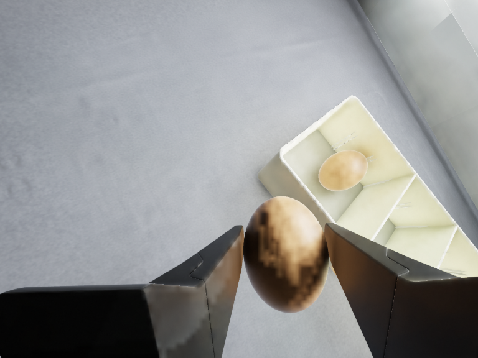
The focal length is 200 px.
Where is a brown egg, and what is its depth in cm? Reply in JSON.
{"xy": [289, 245], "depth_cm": 8.4}
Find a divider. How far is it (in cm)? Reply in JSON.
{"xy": [369, 209], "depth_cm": 21.0}
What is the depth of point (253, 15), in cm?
28.2
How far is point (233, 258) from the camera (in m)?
0.081
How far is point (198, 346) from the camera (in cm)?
5.2
